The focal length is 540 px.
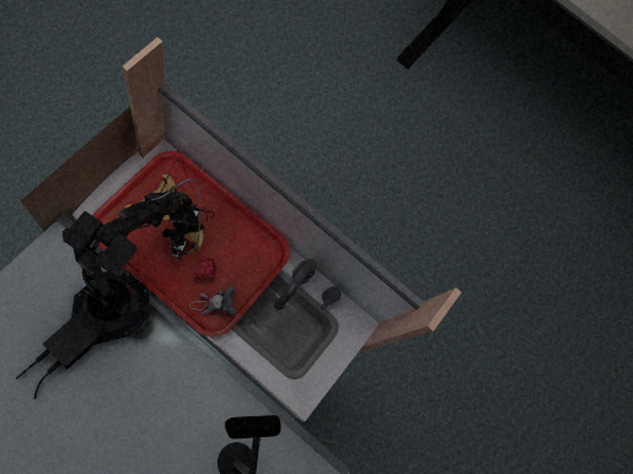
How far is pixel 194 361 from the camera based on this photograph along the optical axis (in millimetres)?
1163

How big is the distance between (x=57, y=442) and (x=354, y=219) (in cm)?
142.0

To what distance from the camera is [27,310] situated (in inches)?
43.68

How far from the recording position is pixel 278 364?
1215 millimetres

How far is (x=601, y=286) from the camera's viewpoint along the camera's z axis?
2373mm

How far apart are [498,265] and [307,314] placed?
4.028 ft

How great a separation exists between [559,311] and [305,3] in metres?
1.72

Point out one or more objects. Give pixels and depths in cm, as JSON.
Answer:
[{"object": "brown cardboard panel", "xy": [64, 193], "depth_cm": 113.3}]

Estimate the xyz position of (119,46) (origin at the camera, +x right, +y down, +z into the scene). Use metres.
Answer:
(-0.820, -0.791, 2.186)

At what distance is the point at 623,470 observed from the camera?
2.14 meters

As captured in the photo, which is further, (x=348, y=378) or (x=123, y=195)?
(x=348, y=378)

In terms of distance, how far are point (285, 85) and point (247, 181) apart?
4.066 ft

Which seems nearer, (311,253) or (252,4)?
(311,253)

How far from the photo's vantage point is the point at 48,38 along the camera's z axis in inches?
83.49

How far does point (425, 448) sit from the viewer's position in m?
1.99

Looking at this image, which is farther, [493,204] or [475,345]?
[493,204]

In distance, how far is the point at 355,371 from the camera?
6.596ft

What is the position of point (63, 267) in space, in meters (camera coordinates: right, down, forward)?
(-0.566, 0.068, 1.154)
